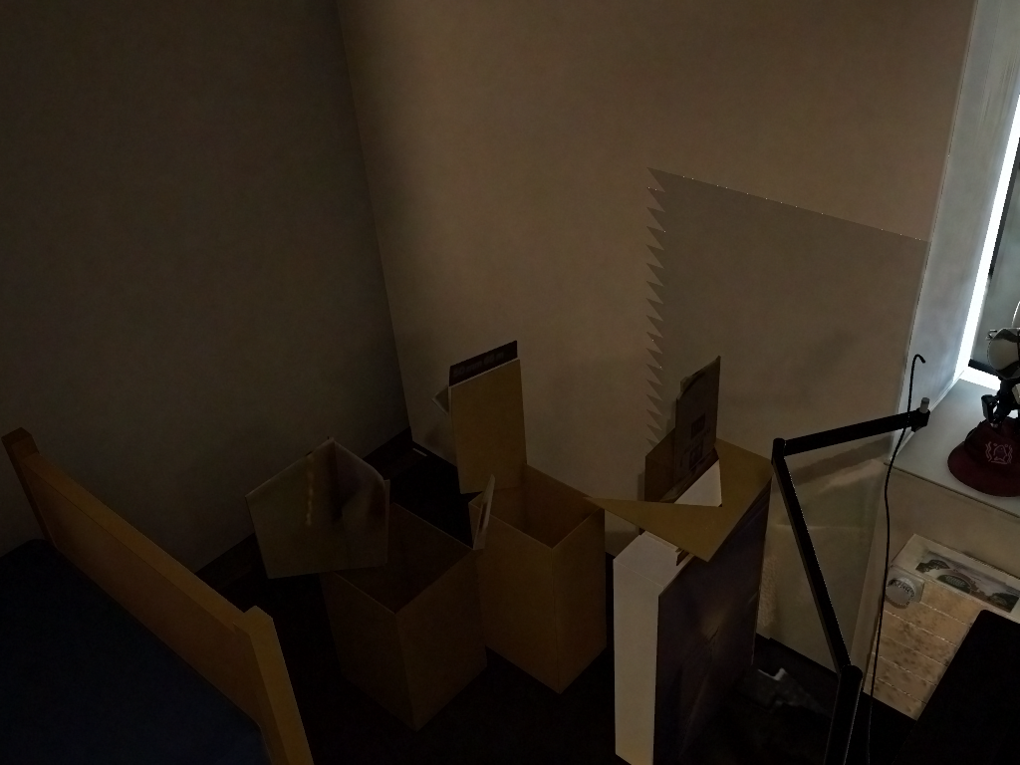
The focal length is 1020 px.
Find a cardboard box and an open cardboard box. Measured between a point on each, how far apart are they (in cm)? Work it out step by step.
Cardboard box: pixel (665, 468), depth ~ 236.0 cm
Open cardboard box: pixel (561, 630), depth ~ 262.7 cm
Gap across the image ~ 49.6 cm
Depth gap = 262.7 - 236.0 = 26.7 cm
Total distance = sqrt(gap across the image**2 + depth gap**2) = sqrt(49.6**2 + 26.7**2) = 56.3 cm
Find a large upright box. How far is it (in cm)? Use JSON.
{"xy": [659, 621], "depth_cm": 214.0}
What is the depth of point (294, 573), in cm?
246.2
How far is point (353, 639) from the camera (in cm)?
267.5
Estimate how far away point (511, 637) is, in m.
2.784
